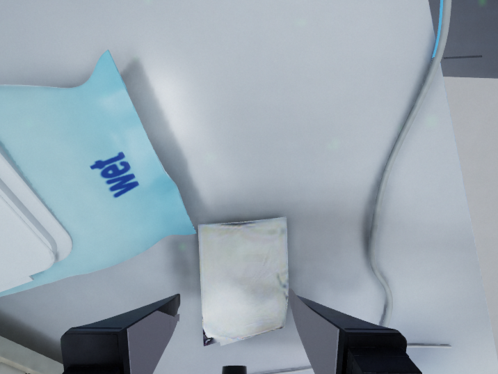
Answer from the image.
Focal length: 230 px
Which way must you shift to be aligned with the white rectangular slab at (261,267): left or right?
right
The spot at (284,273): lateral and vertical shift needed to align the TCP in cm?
right: 4.0, up: 1.7
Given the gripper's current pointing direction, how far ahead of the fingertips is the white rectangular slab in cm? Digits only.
0.7
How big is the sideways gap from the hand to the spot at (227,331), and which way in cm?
left: 0.7
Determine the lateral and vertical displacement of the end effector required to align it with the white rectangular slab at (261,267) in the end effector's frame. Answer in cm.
right: 2.1, up: 2.3
